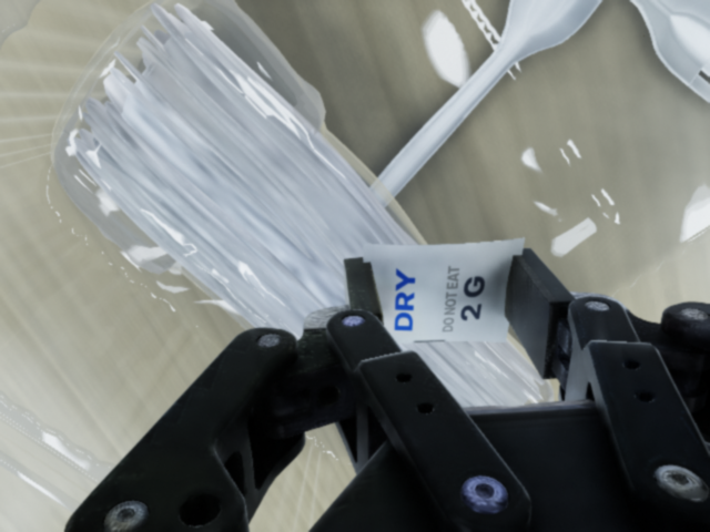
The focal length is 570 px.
Compared with the spot at pixel (580, 408), the white fork near (547, 21) is farther from the lens by 3.9 in.
Compared with the spot at pixel (600, 365), the spot at pixel (49, 503) is farther from the lens by 7.8 in.
Compared with the spot at pixel (251, 476), the spot at pixel (488, 267) is farther from the lens by 2.2 in.
Compared with the spot at pixel (377, 380), the spot at pixel (366, 337) is farther from the lens by 0.8 in.
The direct distance between the spot at pixel (488, 267) and the small white sachet near (454, 278) works out to 0.4 in.
